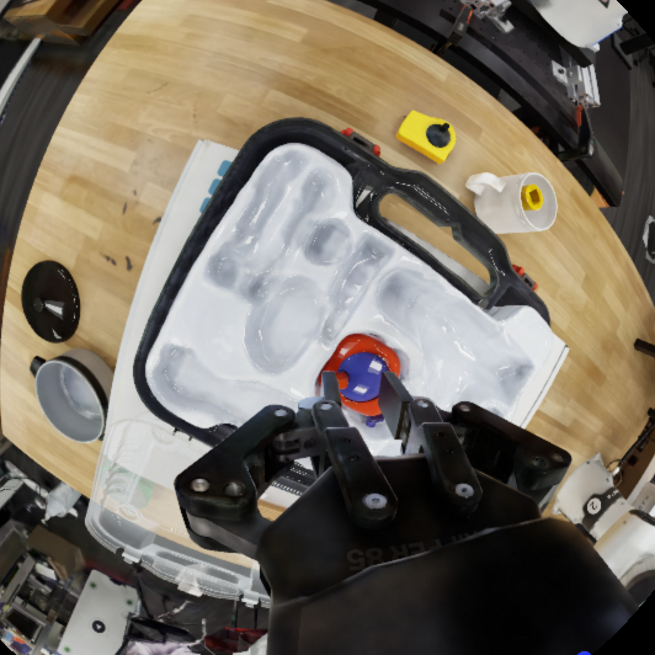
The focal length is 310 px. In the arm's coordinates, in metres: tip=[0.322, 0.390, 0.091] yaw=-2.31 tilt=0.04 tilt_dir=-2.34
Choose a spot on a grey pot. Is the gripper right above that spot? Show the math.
Grey pot: at (70, 406)
Going straight down, the gripper lands at: (348, 369)
Error right in the picture ≈ -0.369 m
Error up in the picture ≈ -0.146 m
Picture right, in the arm's axes = (cos(yaw), sin(yaw)) = (cos(-2.31), sin(-2.31)) = (-0.674, -0.739)
Picture up, in the arm's axes = (-sin(yaw), cos(yaw)) = (0.739, -0.674)
Move = error right × picture right + error up × picture up = -0.369 × (-0.674, -0.739) + (-0.146) × (0.739, -0.674) = (0.141, 0.371) m
Goal = tip + move = (0.322, 0.390) + (0.141, 0.371) = (0.463, 0.761) m
Length of the move = √(0.141² + 0.371²) = 0.397 m
Lined up (within 0.02 m)? 0.397 ≥ 0.02, so no
